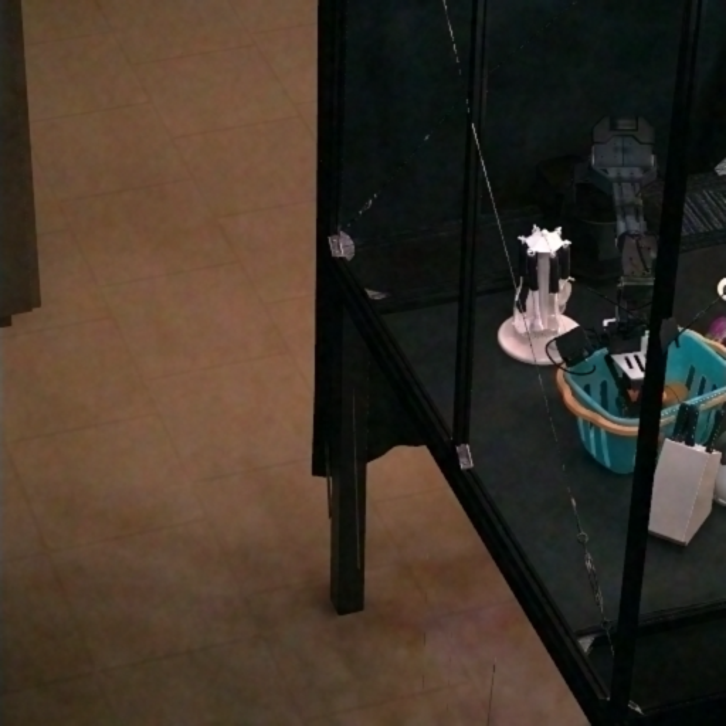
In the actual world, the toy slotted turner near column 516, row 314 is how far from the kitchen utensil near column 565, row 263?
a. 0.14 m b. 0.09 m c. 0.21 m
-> a.
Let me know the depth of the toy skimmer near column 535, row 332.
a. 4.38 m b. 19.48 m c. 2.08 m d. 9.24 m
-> a.
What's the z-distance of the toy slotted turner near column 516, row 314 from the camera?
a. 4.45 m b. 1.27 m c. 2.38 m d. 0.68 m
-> a.
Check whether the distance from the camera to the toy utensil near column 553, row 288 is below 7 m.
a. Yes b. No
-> a.
